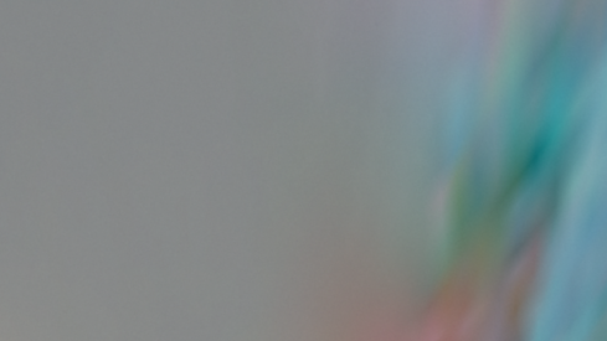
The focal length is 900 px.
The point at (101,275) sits 0.035 m from the camera.
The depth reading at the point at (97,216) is 0.033 m.
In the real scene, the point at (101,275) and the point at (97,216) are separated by 0.004 m, point to point.
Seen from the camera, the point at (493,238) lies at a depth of 0.032 m.
